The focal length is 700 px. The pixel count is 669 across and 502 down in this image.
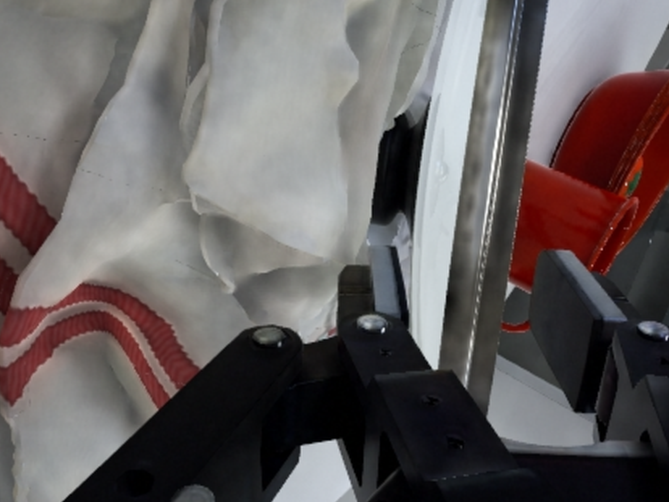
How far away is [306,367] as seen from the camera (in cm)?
12.1

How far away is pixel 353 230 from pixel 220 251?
0.117 ft

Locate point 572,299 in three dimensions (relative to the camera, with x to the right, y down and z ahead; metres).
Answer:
(0.048, 0.010, 0.143)

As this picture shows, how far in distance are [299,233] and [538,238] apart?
0.304 m

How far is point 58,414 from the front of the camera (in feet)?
0.575

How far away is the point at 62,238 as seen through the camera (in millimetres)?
147

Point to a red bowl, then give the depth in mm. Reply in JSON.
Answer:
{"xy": [626, 104], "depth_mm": 513}

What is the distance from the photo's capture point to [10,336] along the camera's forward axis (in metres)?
0.151

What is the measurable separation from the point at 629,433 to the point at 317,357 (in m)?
0.052

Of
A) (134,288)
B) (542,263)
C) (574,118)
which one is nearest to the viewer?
(542,263)

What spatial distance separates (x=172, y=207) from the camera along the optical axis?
0.563 feet

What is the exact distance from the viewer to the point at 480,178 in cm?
14.4

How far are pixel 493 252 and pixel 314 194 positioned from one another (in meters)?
0.042

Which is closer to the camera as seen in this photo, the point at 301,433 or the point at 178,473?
the point at 178,473

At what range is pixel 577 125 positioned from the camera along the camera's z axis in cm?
53.3

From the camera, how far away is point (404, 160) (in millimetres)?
255

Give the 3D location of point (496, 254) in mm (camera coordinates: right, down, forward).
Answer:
(35, 1, 151)

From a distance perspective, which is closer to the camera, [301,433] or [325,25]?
[301,433]
